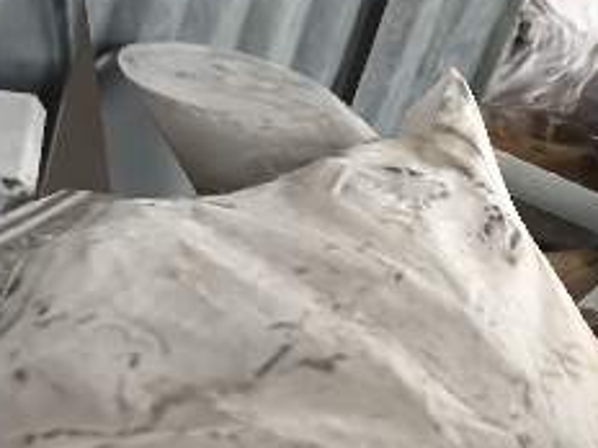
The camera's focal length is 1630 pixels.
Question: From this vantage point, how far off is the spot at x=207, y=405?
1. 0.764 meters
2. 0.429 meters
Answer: 1

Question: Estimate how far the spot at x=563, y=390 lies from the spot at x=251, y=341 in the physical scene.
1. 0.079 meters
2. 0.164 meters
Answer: 2

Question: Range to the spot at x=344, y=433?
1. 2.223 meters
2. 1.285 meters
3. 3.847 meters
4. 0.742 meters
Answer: 4

